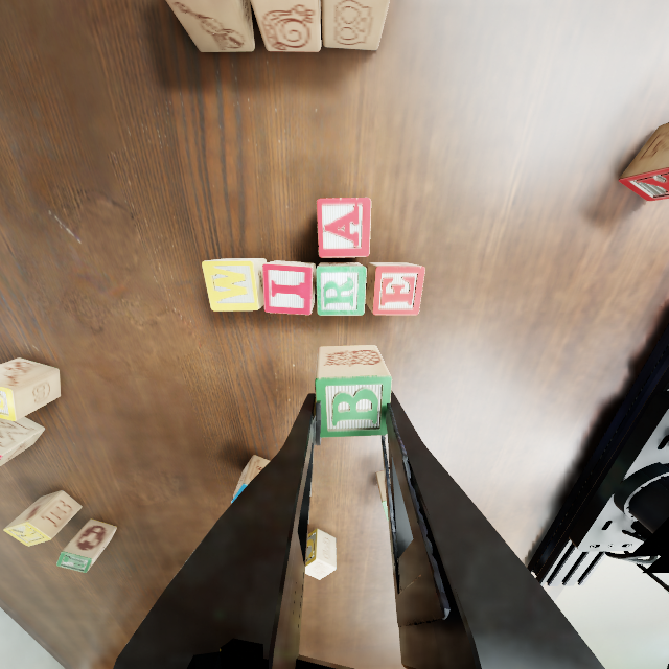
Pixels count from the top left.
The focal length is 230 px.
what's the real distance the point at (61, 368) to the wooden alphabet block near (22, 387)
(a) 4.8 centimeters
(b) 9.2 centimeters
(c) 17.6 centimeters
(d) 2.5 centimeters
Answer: d
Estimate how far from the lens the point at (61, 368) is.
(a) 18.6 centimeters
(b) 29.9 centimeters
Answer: a
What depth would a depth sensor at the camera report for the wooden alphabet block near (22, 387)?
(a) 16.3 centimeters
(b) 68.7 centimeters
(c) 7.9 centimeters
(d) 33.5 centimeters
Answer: a
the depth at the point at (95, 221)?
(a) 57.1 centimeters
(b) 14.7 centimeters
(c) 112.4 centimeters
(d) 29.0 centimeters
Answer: b
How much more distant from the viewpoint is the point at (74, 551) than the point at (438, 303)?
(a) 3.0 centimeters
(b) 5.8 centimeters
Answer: b
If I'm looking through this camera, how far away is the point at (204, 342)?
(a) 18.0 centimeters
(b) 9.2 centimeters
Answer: a
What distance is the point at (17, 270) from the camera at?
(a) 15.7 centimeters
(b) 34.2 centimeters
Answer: a
